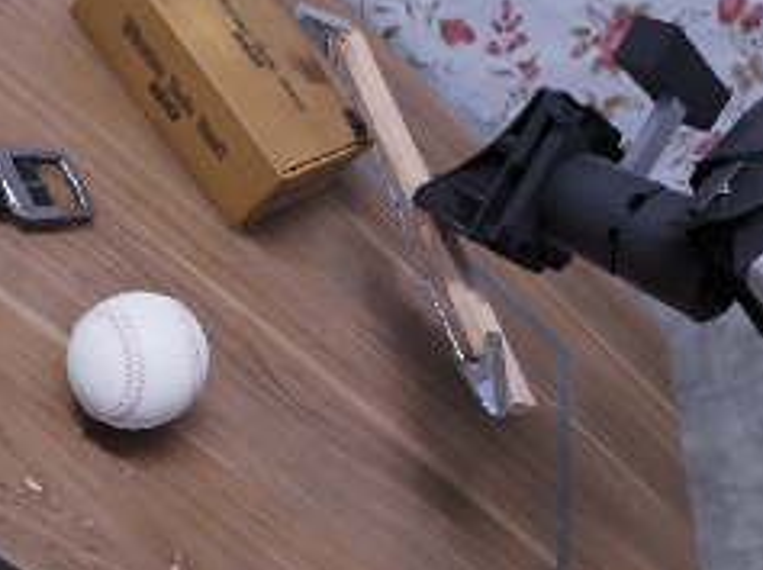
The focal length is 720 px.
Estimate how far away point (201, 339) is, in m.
0.372
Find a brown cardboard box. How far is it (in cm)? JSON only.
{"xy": [204, 37], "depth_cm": 50.8}
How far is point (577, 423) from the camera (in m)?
0.731
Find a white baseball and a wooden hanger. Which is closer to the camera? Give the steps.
White baseball: at (114, 381), depth ≈ 34.2 cm
Wooden hanger: at (481, 330), depth ≈ 44.5 cm
Compare the depths: 34.2 < 44.5
Closer: white baseball
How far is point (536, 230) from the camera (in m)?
0.428
